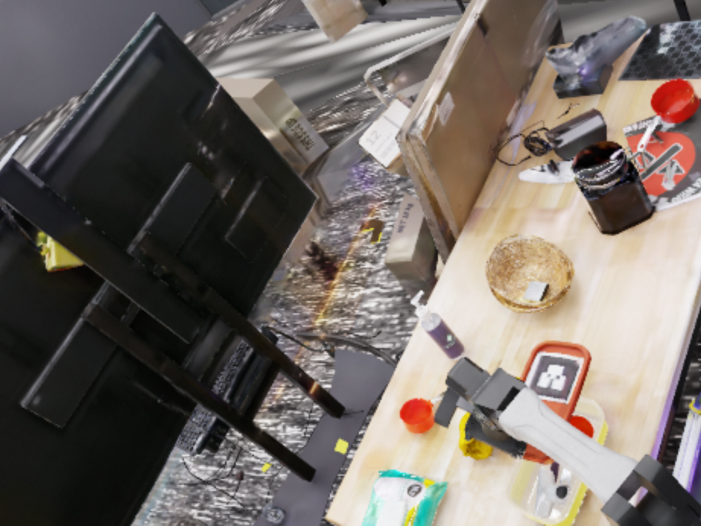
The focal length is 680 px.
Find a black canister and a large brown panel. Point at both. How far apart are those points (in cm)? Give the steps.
Black canister: at (615, 190), depth ~ 143.5 cm
Large brown panel: at (476, 90), depth ~ 175.5 cm
Offset in the image plane ~ 36.0 cm
Depth offset = 175.5 - 143.5 = 32.0 cm
Straight-line distance = sqrt(offset in the image plane**2 + depth offset**2) = sqrt(36.0**2 + 32.0**2) = 48.2 cm
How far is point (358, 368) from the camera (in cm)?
275.1
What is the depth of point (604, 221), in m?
1.497
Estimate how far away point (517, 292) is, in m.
1.544
